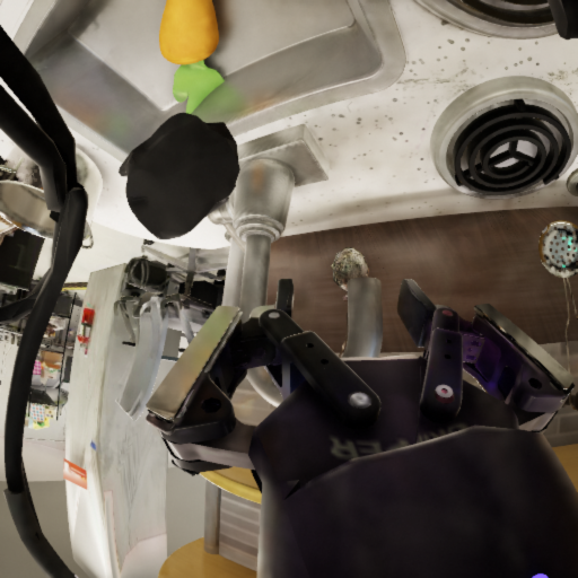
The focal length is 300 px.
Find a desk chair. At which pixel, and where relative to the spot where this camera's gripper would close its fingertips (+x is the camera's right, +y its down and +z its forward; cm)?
(138, 393), offset (-76.6, 50.8, 110.2)

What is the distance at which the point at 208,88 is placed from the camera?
0.713 ft

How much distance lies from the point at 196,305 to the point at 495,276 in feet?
4.926

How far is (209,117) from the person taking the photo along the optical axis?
0.696 ft

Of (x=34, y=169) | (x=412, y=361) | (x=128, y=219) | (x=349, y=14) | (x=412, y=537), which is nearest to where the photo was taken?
(x=412, y=537)

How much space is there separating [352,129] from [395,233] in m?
0.144

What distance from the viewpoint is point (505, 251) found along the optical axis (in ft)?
0.810

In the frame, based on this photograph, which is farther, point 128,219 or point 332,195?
point 128,219

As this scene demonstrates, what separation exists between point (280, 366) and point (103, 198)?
0.314m

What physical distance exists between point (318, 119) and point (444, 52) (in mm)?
100

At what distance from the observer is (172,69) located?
0.204 metres

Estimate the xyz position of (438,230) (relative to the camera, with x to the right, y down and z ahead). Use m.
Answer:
(0.158, -0.062, 0.287)

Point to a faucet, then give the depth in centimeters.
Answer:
(367, 301), 14.7 centimeters

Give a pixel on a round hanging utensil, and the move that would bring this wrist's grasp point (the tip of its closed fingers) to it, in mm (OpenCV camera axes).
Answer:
(552, 231), offset (180, -46, 3)

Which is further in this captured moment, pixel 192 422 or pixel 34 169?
pixel 34 169

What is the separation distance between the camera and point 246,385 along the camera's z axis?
310 mm

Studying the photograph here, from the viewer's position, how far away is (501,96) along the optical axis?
126 millimetres

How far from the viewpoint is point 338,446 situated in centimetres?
6.7

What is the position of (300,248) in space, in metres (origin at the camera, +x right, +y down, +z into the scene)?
(0.014, -0.049, 0.361)

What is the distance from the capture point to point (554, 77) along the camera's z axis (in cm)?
10.2

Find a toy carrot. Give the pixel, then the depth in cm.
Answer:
[192, 45], 15.2 cm
